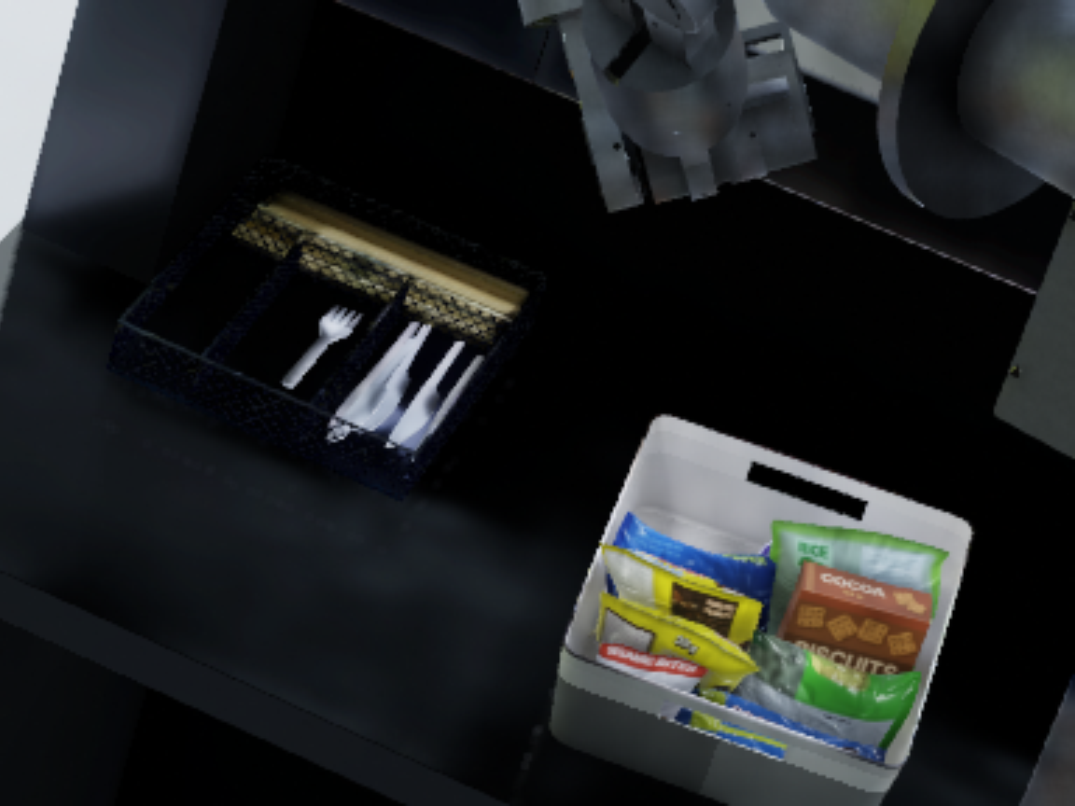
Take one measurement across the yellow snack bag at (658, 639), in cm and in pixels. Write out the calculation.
True size ≈ 11.4 cm
Edges: (599, 613), (744, 676)
Size in the image = sqrt((744 - 599)^2 + (676 - 613)^2) = 158 px
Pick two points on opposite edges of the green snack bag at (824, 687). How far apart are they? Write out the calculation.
True size ≈ 5.1 cm
Edges: (814, 729), (832, 660)
Size in the image = sqrt((832 - 814)^2 + (729 - 660)^2) = 71 px
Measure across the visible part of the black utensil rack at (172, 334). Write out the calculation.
True size ≈ 26.4 cm
Edges: (175, 254), (481, 391)
Size in the image = sqrt((481 - 175)^2 + (391 - 254)^2) = 335 px
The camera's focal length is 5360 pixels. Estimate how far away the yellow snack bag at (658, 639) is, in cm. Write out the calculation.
Distance from the camera = focal length * true size / size in the image = 5360 * 11.4 / 158 = 386.7 cm
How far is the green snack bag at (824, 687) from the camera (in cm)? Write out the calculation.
Distance from the camera = focal length * true size / size in the image = 5360 * 5.1 / 71 = 385.0 cm
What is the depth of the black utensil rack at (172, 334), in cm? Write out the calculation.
Distance from the camera = focal length * true size / size in the image = 5360 * 26.4 / 335 = 422.4 cm
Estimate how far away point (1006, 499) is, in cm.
423.1
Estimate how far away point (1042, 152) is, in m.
3.04
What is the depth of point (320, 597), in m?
3.90
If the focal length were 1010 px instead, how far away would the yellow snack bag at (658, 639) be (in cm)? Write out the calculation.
Distance from the camera = focal length * true size / size in the image = 1010 * 11.4 / 158 = 72.9 cm
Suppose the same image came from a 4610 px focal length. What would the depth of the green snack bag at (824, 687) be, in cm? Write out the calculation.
Distance from the camera = focal length * true size / size in the image = 4610 * 5.1 / 71 = 331.1 cm
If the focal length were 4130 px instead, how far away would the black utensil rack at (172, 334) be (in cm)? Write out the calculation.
Distance from the camera = focal length * true size / size in the image = 4130 * 26.4 / 335 = 325.5 cm
